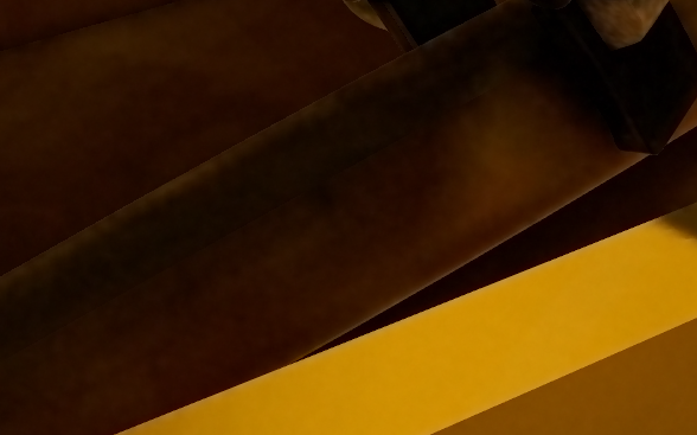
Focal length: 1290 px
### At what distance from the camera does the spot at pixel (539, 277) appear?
11.7cm

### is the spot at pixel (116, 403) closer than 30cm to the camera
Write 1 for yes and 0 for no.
1

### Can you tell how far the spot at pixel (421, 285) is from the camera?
21.9cm

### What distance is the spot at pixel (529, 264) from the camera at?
25.4cm

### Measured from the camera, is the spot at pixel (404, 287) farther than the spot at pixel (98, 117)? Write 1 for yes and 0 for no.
0

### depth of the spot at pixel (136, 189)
28.3cm

